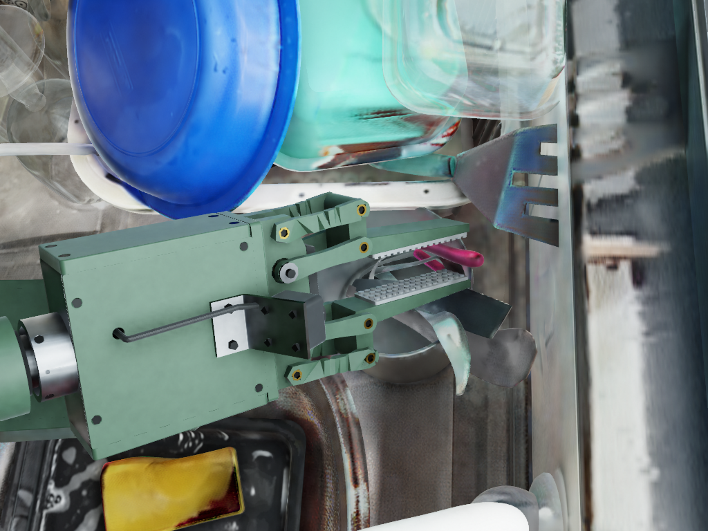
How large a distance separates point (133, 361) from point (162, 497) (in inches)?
13.33

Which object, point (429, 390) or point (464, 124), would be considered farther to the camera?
point (464, 124)

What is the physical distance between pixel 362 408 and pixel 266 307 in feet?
0.772

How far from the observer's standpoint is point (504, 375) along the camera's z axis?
1.535ft

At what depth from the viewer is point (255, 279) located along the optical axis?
0.377m

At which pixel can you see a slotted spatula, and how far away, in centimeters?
(520,151), 46.2 centimeters

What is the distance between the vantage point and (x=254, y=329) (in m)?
0.376

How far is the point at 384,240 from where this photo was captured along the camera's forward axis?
0.427 meters

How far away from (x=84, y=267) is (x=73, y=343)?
33 millimetres

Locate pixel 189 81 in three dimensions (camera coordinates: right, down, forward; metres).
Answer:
(-0.086, -0.097, 0.417)

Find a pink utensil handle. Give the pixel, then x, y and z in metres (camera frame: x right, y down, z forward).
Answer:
(470,260), at (0.069, -0.003, 0.469)

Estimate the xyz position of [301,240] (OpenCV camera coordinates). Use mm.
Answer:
(-26, -12, 397)

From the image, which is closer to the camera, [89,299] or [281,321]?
[89,299]

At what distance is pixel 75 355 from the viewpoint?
0.336 m

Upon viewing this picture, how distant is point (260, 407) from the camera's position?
69.4 cm

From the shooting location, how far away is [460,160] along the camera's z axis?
0.498 metres

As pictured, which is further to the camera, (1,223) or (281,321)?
(1,223)

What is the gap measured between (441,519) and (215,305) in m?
0.159

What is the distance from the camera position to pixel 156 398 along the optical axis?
361mm
